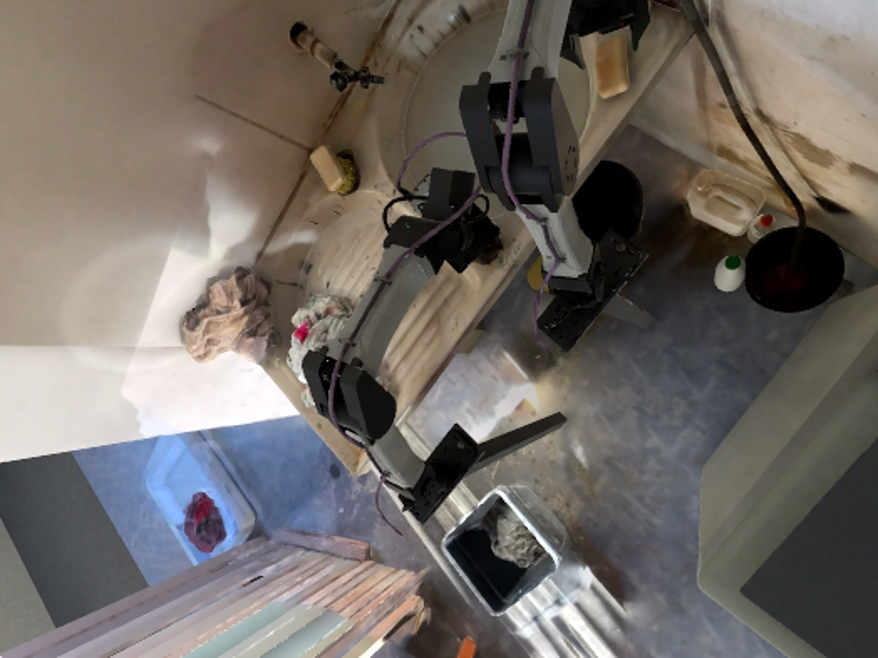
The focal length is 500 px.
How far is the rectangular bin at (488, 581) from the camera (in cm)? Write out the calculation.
Real size ≈ 37.7 cm
Edges: (464, 579), (547, 510)
Size in the image = √((547 - 464)² + (579 - 510)²) = 108 px
Depth = focal length × real size / size in the image = 500 × 37.7 / 108 = 174.5 cm
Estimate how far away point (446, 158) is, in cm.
106.9
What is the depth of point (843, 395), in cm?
72.5
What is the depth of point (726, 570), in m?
0.780
